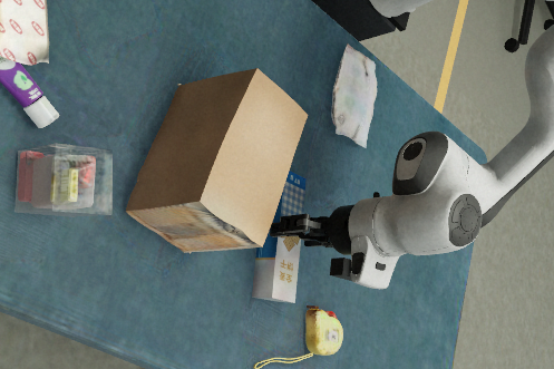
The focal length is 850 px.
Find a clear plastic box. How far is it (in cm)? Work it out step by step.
Pixel: (83, 178)
Opposite edges: (16, 177), (112, 182)
Size in pixels = sqrt((112 - 16)^2 + (182 - 177)^2) = 96 px
Physical size ≈ 12.7 cm
Depth = focal length * physical size / size in pixels = 850 * 12.7 / 96 = 112.4 cm
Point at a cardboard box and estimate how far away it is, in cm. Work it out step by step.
Pixel: (227, 157)
Opposite edges: (184, 252), (253, 69)
Size in pixels = sqrt((253 - 184)^2 + (252 - 69)^2) = 196 px
Physical size ≈ 29.0 cm
Depth = focal length * physical size / size in pixels = 850 * 29.0 / 196 = 125.8 cm
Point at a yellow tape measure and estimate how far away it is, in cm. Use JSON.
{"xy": [326, 330], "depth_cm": 142.6}
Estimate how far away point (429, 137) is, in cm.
119.4
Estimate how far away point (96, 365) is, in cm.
201.6
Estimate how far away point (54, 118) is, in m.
1.115
